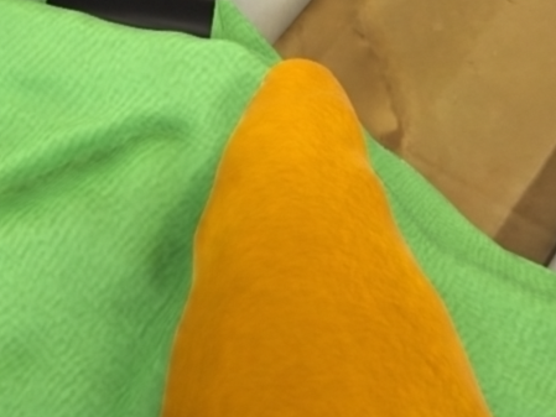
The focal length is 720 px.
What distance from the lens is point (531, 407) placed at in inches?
6.83

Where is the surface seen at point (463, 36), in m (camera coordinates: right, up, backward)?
(0.083, 0.077, -0.313)

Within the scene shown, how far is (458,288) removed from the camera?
19.0 centimetres

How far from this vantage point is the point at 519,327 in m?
0.183

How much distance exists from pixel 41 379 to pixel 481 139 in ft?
0.642

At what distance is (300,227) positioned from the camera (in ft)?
0.297

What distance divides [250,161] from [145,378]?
84 mm

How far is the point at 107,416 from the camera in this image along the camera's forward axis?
172 mm

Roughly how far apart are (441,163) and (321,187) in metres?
0.206

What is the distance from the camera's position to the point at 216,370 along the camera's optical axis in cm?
7.9

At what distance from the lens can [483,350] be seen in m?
0.181

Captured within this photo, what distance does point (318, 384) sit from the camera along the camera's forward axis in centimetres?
7.4

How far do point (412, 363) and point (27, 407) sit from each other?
0.125 m

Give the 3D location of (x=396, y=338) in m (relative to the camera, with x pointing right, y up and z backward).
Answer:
(0.013, -0.014, -0.079)

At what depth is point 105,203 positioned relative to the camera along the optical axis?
0.182 m

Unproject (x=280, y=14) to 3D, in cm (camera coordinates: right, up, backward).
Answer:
(0.1, 8.7, -31.5)
